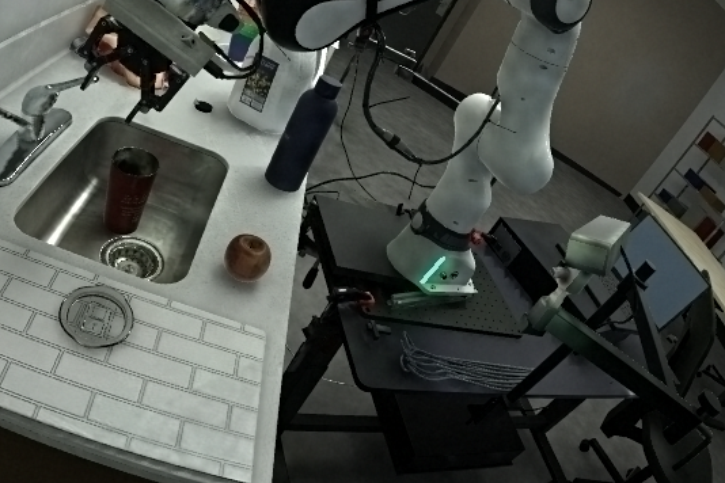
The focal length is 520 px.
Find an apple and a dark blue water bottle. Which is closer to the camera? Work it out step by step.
Apple: pixel (240, 253), depth ≈ 67.6 cm
Dark blue water bottle: pixel (312, 109), depth ≈ 83.1 cm
Depths: 67.6 < 83.1
Closer to the camera: apple
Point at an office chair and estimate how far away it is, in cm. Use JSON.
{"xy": [689, 457], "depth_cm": 155.7}
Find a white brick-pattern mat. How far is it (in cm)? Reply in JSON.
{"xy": [186, 377], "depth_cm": 54.9}
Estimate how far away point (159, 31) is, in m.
0.46
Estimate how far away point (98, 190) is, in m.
0.92
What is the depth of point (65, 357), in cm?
48.5
